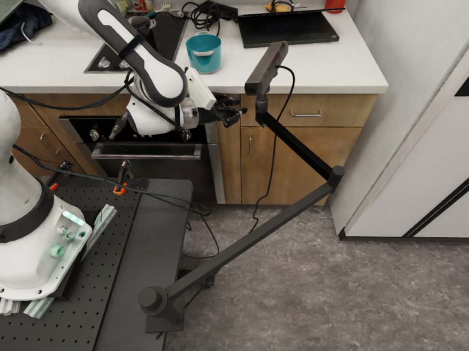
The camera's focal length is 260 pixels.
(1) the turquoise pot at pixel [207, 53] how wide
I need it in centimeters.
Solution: Probably around 10.9cm.
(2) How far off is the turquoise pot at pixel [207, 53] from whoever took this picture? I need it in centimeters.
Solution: Roughly 77.5cm.
